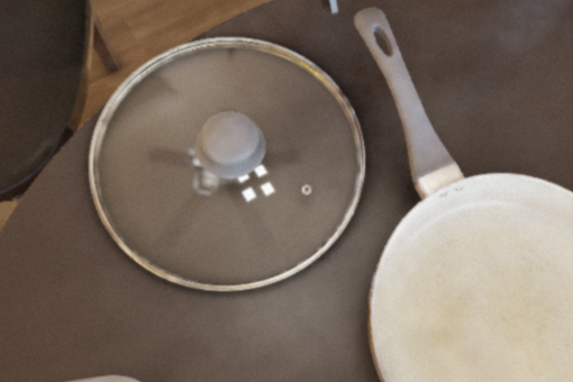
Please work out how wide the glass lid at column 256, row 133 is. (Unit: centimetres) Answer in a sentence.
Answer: The width across the glass lid at column 256, row 133 works out to 26.8 cm.
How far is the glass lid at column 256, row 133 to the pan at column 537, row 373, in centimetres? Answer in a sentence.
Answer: Measured point to point, the glass lid at column 256, row 133 and the pan at column 537, row 373 are 35.4 cm apart.
